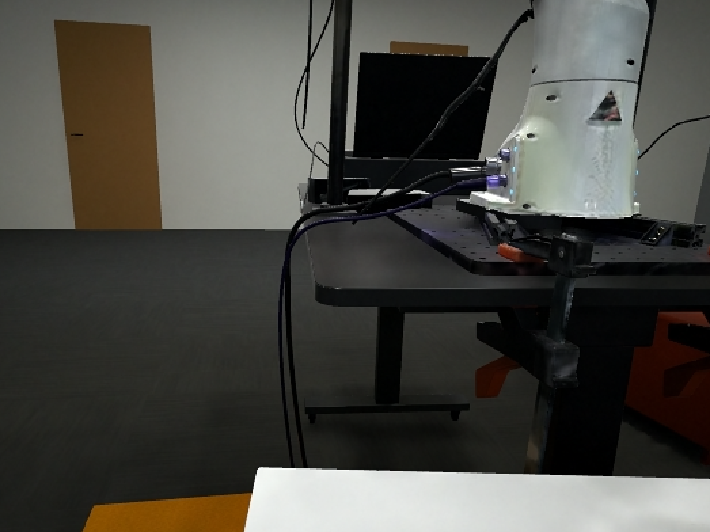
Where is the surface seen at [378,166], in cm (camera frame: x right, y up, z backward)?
(5.6, 24.4, -119.7)

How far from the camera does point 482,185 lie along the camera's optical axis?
0.605 metres

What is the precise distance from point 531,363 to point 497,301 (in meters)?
0.064

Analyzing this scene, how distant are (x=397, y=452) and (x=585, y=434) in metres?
1.066

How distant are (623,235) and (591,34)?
0.236 m

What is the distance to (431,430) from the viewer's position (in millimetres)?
1660

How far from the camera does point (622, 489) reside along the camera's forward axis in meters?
0.295

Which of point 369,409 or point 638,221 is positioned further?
point 369,409

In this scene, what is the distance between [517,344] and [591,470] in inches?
9.16

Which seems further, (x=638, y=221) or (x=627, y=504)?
(x=638, y=221)

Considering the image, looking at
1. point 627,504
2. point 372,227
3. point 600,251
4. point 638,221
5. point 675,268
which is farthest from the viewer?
point 372,227

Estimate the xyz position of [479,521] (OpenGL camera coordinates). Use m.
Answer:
(0.066, -0.136, -0.260)

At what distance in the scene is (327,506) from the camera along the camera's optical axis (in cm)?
26.2

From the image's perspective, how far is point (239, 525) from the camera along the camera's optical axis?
1188 millimetres

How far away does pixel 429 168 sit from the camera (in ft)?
3.991

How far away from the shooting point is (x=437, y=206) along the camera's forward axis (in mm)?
869

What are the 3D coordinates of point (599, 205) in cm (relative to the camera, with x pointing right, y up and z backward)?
(26.1, 6.4, -53.6)

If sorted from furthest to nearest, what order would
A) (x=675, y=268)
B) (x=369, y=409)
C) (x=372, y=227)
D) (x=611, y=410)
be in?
(x=369, y=409), (x=372, y=227), (x=611, y=410), (x=675, y=268)

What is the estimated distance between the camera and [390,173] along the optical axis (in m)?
1.205

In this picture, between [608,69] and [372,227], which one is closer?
[608,69]

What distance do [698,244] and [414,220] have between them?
32.4cm

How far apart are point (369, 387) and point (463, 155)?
1.048 metres

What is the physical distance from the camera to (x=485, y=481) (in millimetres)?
293
